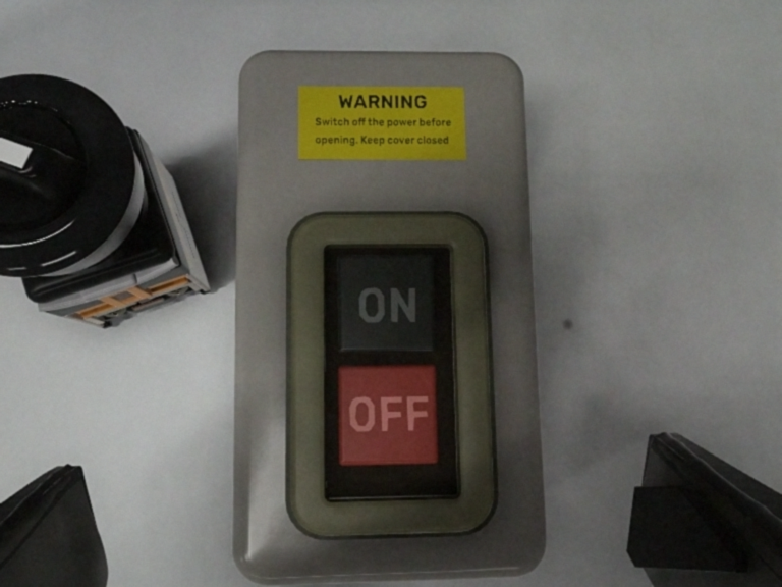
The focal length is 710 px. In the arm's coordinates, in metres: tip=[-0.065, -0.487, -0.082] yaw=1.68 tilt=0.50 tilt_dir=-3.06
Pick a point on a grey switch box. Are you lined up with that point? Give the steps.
Grey switch box: pixel (430, 470)
Spot straight below the gripper: (377, 488)
Gap right in the image ≈ 0.008 m
Gap up in the image ≈ 0.003 m
Image right, in the arm's axes = (cos(yaw), sin(yaw)) = (cos(1.68), sin(1.68)) = (-0.109, 0.994)
Image up, in the arm's axes = (-sin(yaw), cos(yaw)) = (-0.994, -0.109)
Move = gap right · image right + gap up · image up = 0.008 · (-0.109, 0.994) + 0.003 · (-0.994, -0.109) = (-0.004, 0.008) m
New position = tip + move = (-0.065, -0.487) + (-0.004, 0.008) = (-0.069, -0.479) m
Distance to move = √((-0.004)² + 0.008²) = 0.009 m
Lined up (within 0.02 m)? 0.009 < 0.02, so yes
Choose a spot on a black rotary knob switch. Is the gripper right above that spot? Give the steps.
Black rotary knob switch: pixel (117, 241)
Spot straight below the gripper: (377, 488)
Gap right in the image ≈ -0.043 m
Gap up in the image ≈ 0.043 m
Image right, in the arm's axes = (cos(yaw), sin(yaw)) = (cos(1.68), sin(1.68)) = (-0.109, 0.994)
Image up, in the arm's axes = (-sin(yaw), cos(yaw)) = (-0.994, -0.109)
Move = gap right · image right + gap up · image up = -0.043 · (-0.109, 0.994) + 0.043 · (-0.994, -0.109) = (-0.038, -0.047) m
New position = tip + move = (-0.065, -0.487) + (-0.038, -0.047) = (-0.103, -0.534) m
Distance to move = √((-0.038)² + (-0.047)²) = 0.060 m
Lined up (within 0.02 m)? 0.060 ≥ 0.02, so no
